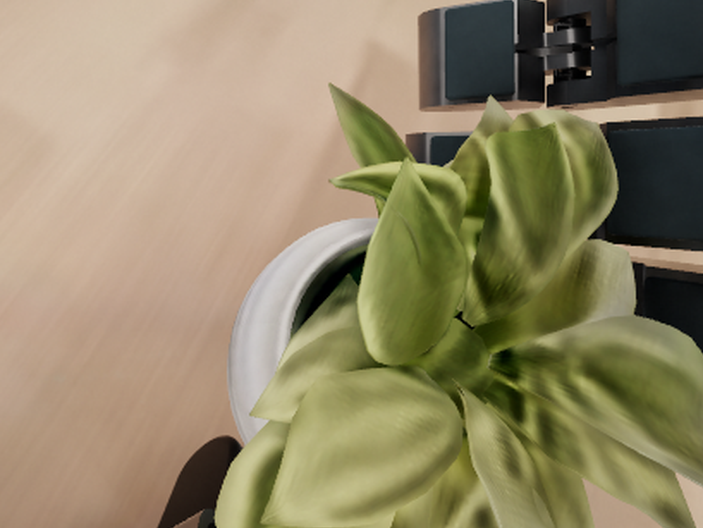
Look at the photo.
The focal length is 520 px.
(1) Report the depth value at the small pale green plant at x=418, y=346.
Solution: about 94 mm
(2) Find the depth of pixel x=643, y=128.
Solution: about 117 mm
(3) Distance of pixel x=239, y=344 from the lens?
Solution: about 116 mm
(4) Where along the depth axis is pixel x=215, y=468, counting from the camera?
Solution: about 103 mm
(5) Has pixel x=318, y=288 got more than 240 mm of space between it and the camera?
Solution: nope
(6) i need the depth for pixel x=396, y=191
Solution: about 83 mm
